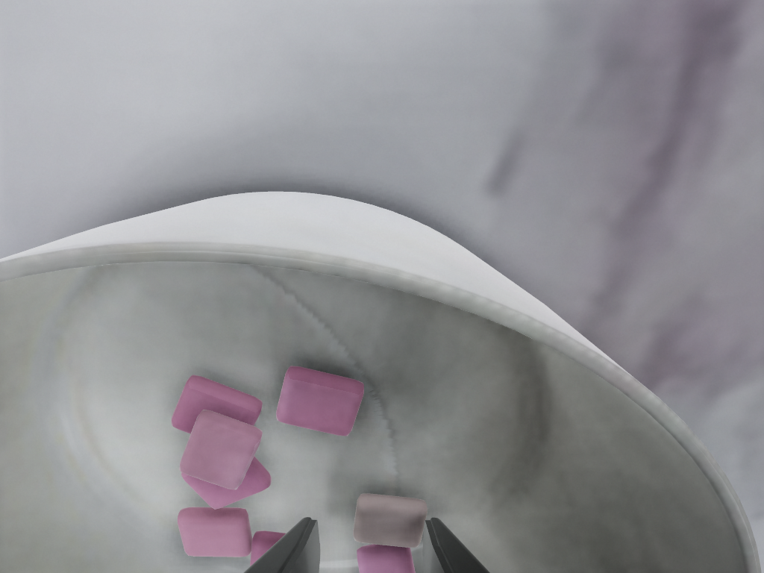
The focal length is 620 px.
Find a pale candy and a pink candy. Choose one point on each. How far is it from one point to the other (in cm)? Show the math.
Pale candy: pixel (394, 521), depth ≈ 12.3 cm
Pink candy: pixel (219, 533), depth ≈ 12.4 cm
Difference in the image plane ≈ 3.5 cm
Depth difference = 12.4 - 12.3 = 0.1 cm
Total distance = sqrt(difference in the image plane^2 + depth difference^2) = sqrt(3.5^2 + 0.1^2) = 3.5 cm
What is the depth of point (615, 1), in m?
0.084
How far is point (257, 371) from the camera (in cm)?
11.3
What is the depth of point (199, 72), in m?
0.090
